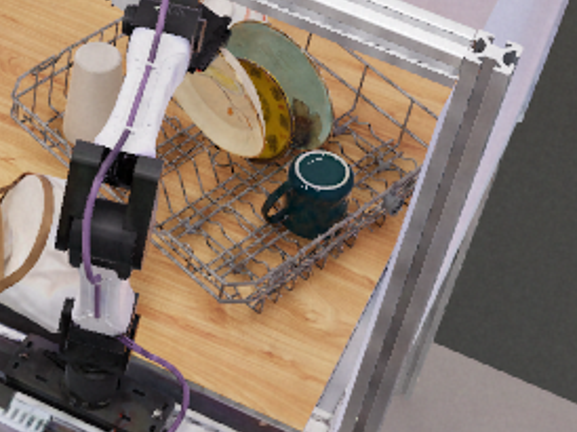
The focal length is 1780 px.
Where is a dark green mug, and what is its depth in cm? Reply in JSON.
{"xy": [329, 180], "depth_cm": 225.9}
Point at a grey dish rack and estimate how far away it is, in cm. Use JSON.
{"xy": [392, 201], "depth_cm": 225.5}
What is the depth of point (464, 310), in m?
3.24
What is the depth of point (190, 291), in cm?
224.6
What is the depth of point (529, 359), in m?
3.18
